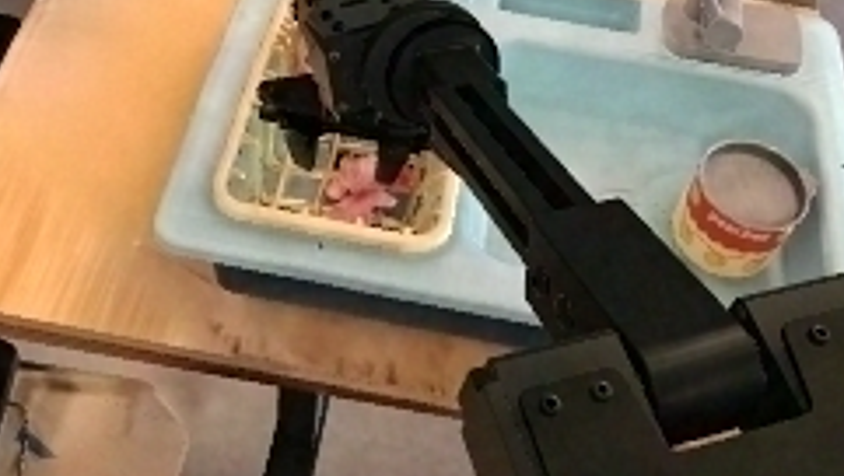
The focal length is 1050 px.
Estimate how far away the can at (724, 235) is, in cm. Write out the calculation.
True size ≈ 6.1 cm
Edges: (676, 209), (769, 261)
Size in pixels = √((769 - 676)² + (261 - 209)²) = 107 px
Distance = focal length × true size / size in pixels = 1050 × 6.1 / 107 = 59.9 cm
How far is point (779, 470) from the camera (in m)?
0.220
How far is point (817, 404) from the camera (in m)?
0.230
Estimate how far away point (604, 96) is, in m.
0.694
